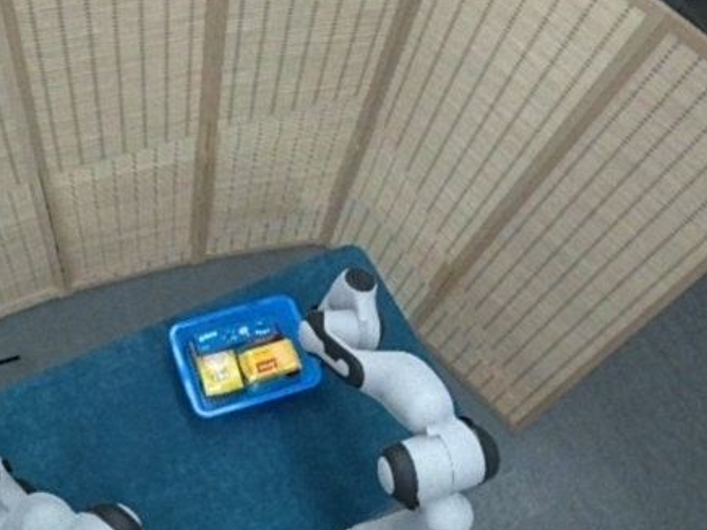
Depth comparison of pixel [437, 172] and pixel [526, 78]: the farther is pixel [437, 172].
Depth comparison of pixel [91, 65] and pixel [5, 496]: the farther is pixel [91, 65].
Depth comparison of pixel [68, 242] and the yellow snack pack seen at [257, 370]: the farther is pixel [68, 242].
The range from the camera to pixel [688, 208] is 2.00 m.
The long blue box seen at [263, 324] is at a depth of 2.12 m.
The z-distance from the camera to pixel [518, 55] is 2.09 m.
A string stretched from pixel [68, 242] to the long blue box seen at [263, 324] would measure 0.94 m.
